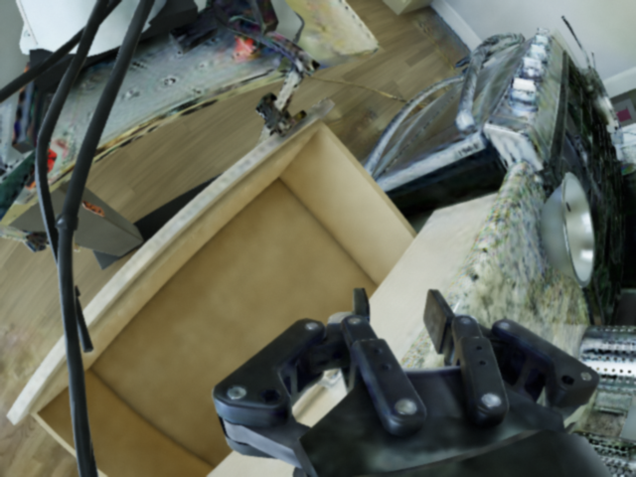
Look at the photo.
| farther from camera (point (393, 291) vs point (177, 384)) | Point (177, 384) |
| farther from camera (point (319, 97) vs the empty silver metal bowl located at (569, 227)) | Point (319, 97) |
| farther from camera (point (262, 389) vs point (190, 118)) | Point (190, 118) |
